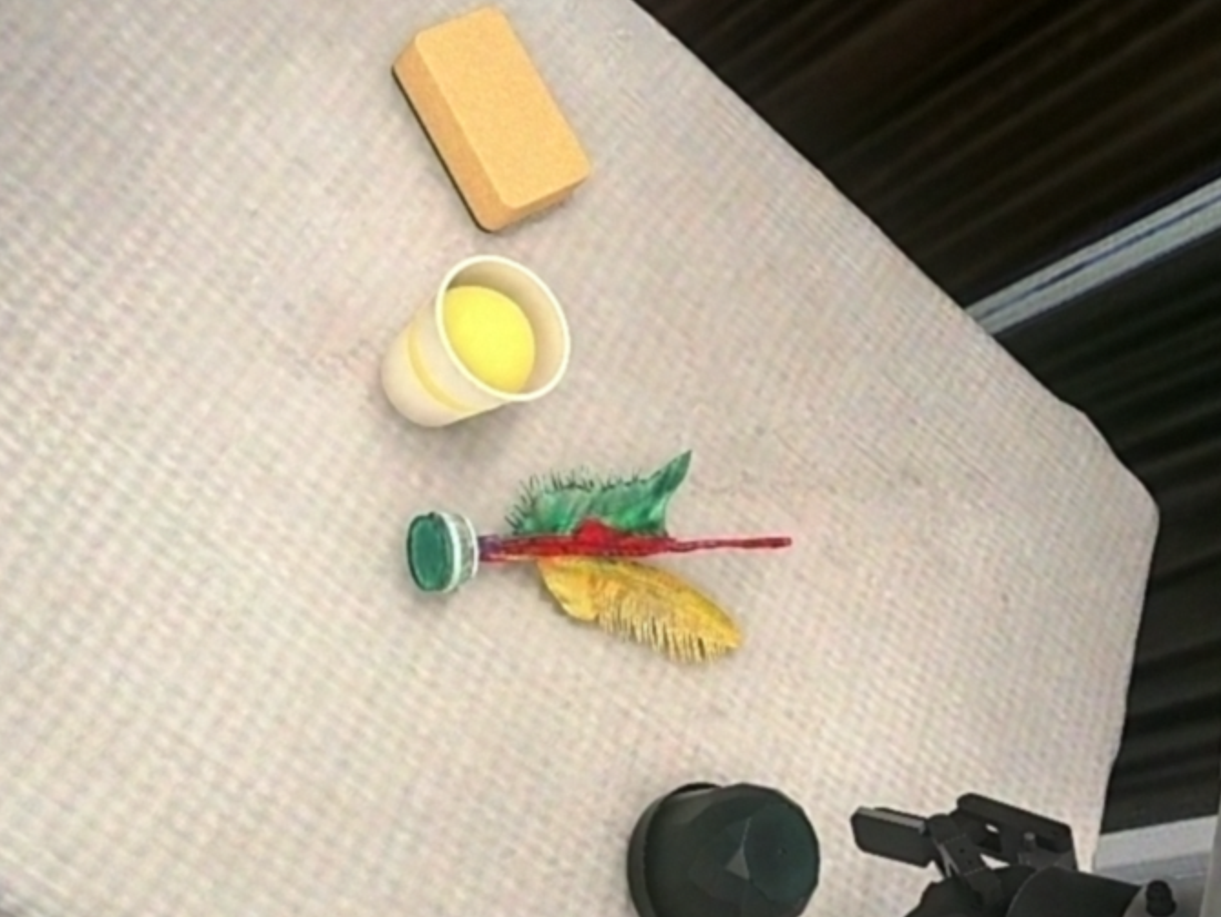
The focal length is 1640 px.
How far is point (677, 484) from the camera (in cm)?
84.8
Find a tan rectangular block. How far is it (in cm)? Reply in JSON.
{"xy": [471, 55], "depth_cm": 87.0}
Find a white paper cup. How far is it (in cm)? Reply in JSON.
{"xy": [525, 294], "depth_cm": 79.0}
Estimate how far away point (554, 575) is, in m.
0.81
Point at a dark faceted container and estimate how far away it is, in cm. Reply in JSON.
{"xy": [698, 877], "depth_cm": 74.7}
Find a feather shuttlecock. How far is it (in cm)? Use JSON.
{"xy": [664, 595], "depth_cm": 85.0}
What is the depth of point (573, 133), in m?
0.90
